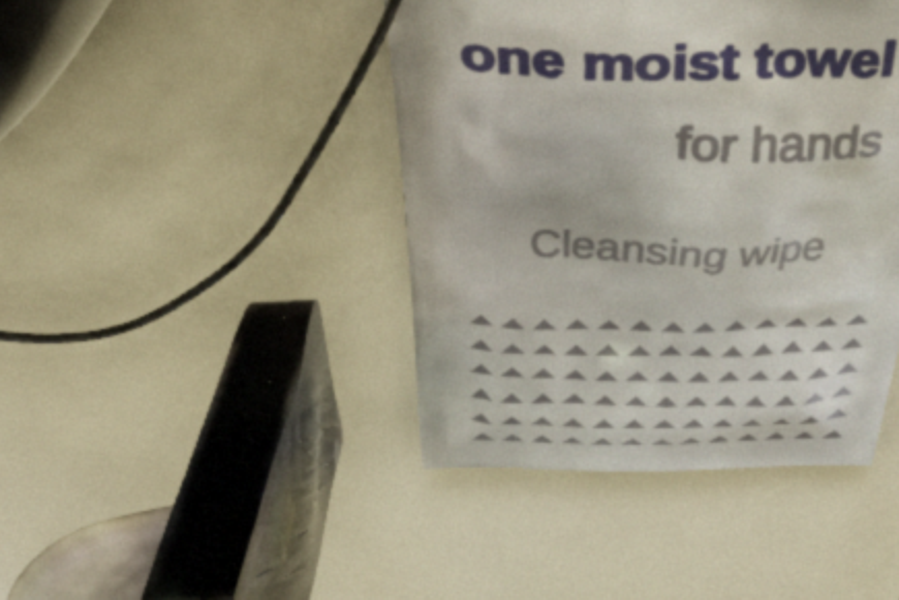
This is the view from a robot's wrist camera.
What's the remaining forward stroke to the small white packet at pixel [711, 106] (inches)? roughly 0.5 in
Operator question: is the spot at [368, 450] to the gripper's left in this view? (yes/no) yes
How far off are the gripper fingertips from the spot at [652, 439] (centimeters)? roughly 3.6 cm
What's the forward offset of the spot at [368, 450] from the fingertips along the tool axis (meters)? roughly 0.016 m
